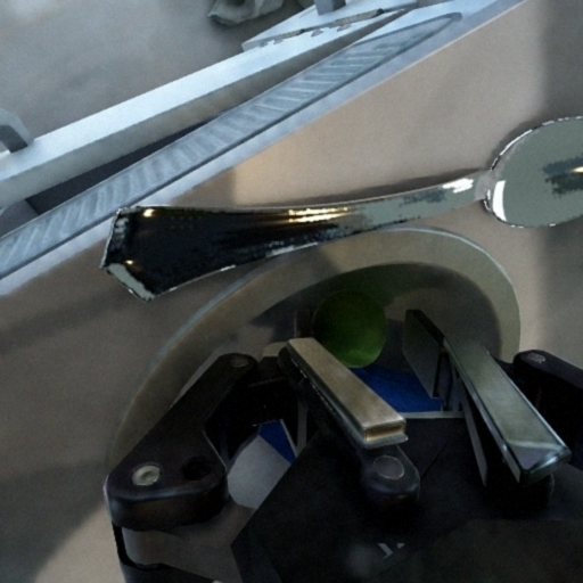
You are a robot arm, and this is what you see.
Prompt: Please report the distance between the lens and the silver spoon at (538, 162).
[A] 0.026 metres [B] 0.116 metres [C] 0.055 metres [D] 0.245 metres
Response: [B]

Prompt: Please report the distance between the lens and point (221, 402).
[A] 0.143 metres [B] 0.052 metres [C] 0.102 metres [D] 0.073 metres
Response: [C]

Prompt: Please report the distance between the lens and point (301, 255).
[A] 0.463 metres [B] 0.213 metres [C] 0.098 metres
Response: [C]

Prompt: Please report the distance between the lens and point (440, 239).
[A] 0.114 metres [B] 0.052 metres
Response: [A]

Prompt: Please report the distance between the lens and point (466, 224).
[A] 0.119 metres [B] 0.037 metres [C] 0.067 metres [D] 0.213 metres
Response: [A]

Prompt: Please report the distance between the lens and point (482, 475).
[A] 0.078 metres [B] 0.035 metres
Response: [A]

